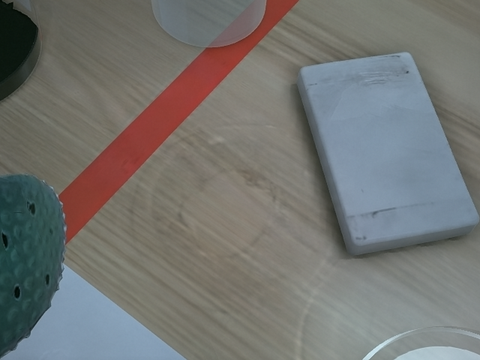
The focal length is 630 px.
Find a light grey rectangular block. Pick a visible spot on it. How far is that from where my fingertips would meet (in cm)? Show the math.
Where the fingertips would meet: pixel (314, 201), depth ≈ 11.9 cm
Light grey rectangular block: pixel (358, 100), depth ≈ 31.5 cm
Ahead = object depth − fingertip depth = 31.5 − 11.9 = 19.6 cm
Right of the fingertips ≈ 4.2 cm
Down from the fingertips ≈ -4.4 cm
Total distance = √(ahead² + right² + down²) = √(19.6² + 4.2² + (-4.4)²) = 20.5 cm
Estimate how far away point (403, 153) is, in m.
0.302
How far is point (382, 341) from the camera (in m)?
0.272
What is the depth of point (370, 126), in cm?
30.8
